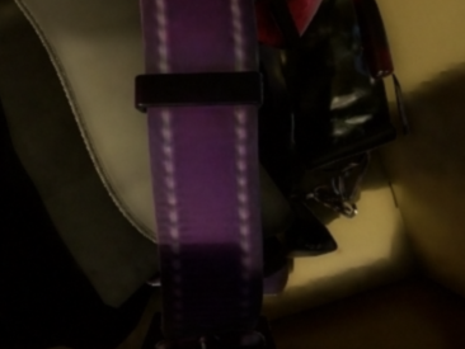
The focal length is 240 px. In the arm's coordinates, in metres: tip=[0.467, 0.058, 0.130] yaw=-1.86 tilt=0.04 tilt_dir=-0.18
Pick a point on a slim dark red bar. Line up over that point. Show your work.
Slim dark red bar: pixel (375, 24)
Where the gripper would land: (210, 244)
Error right in the image ≈ 0.098 m
Error up in the image ≈ 0.140 m
Image right, in the arm's axes = (cos(yaw), sin(yaw)) = (cos(-1.86), sin(-1.86)) = (-0.285, -0.958)
Image up, in the arm's axes = (-sin(yaw), cos(yaw)) = (0.958, -0.285)
Move = error right × image right + error up × image up = 0.098 × (-0.285, -0.958) + 0.140 × (0.958, -0.285) = (0.106, -0.134) m
Goal = tip + move = (0.467, 0.058) + (0.106, -0.134) = (0.573, -0.076) m
Distance to move = √(0.106² + (-0.134)²) = 0.171 m
Lined up to begin with (within 0.02 m)? 0.171 ≥ 0.02, so no
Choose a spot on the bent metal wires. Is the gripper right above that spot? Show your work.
Bent metal wires: pixel (360, 178)
Where the gripper would land: (210, 244)
Error right in the image ≈ 0.099 m
Error up in the image ≈ 0.047 m
Image right, in the arm's axes = (cos(yaw), sin(yaw)) = (cos(-1.86), sin(-1.86)) = (-0.285, -0.958)
Image up, in the arm's axes = (-sin(yaw), cos(yaw)) = (0.958, -0.285)
Move = error right × image right + error up × image up = 0.099 × (-0.285, -0.958) + 0.047 × (0.958, -0.285) = (0.017, -0.108) m
Goal = tip + move = (0.467, 0.058) + (0.017, -0.108) = (0.484, -0.050) m
Distance to move = √(0.017² + (-0.108)²) = 0.109 m
Lined up (within 0.02 m)? 0.109 ≥ 0.02, so no
